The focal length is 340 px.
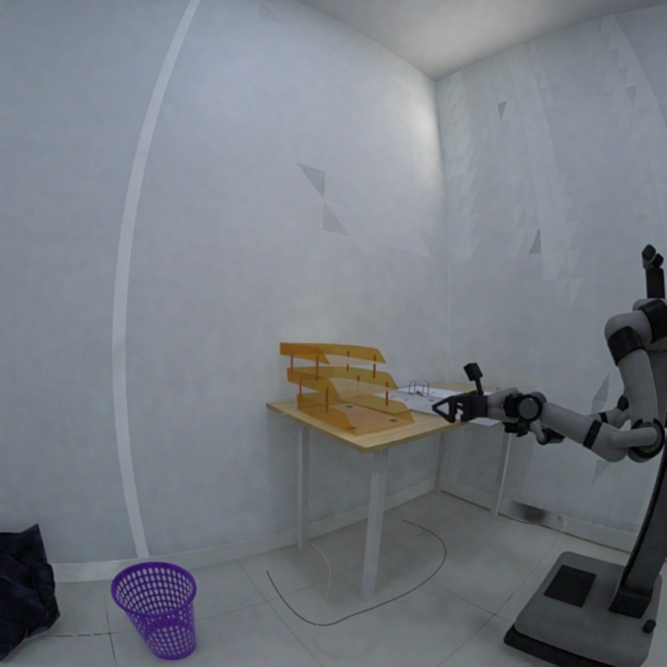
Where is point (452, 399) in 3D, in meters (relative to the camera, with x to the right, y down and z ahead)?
(0.283, 0.157, 0.769)

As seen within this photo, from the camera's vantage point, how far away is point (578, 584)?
698mm

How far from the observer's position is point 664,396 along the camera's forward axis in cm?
55.6

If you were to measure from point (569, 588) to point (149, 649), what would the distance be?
1.34 m

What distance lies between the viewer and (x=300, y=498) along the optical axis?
4.402ft

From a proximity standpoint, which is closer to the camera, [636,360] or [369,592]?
[636,360]

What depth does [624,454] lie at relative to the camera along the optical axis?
18.74 inches

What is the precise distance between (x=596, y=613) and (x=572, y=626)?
0.11m

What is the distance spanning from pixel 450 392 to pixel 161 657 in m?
1.65

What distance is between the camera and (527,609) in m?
0.67

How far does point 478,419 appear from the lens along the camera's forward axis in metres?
1.08

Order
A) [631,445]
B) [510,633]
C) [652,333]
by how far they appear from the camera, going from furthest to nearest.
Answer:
[510,633]
[652,333]
[631,445]

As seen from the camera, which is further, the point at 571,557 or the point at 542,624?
the point at 571,557

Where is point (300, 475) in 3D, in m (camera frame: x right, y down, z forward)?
(-0.141, 0.598, 1.341)

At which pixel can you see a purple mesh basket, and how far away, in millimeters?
(149, 631), 575 millimeters

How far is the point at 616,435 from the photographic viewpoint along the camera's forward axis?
485 mm

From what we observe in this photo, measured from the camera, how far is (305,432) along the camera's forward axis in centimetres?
133.7
